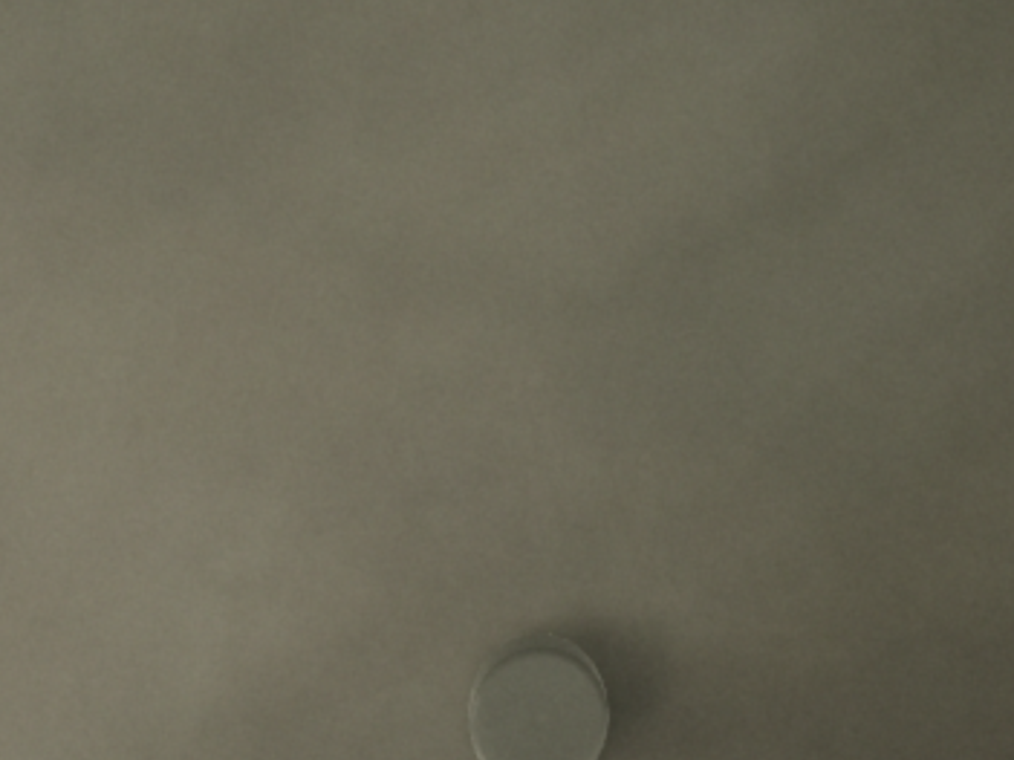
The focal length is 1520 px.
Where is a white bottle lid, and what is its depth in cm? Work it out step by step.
Pixel: (518, 729)
Edges: (468, 713), (609, 713)
Apparent size = 609 - 468 = 141 px
True size ≈ 2.6 cm
Depth = focal length · true size / apparent size = 1520 · 2.6 / 141 = 28.0 cm
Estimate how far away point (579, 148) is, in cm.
27.2
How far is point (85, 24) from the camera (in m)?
0.271
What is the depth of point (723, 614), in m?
0.284
